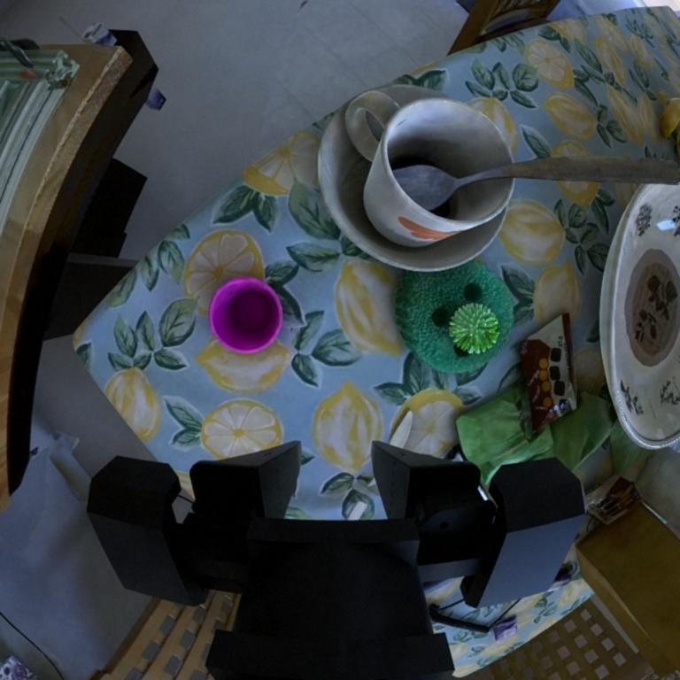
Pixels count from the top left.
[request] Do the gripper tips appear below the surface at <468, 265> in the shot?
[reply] Yes.
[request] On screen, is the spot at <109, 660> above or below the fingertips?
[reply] The spot at <109, 660> appears below the fingertips in the picture.
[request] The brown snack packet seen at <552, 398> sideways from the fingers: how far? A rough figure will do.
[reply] Roughly 21cm right.
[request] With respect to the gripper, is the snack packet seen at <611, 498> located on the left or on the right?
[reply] My answer: right.
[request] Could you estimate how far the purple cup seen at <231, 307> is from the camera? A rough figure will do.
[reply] The depth is 28cm.
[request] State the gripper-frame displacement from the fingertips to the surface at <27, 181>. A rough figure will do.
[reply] I'd say 30cm left, 21cm up and 6cm forward.
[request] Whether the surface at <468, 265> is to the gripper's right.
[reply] Yes.
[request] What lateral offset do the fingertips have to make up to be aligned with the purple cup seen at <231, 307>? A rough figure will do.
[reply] 9cm left.
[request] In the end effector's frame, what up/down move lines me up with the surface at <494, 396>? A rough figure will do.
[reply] Move 2cm down.
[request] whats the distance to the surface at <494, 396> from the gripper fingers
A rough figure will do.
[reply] The surface at <494, 396> is 20cm away.
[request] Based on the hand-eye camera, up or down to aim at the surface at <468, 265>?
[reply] The gripper should go up.
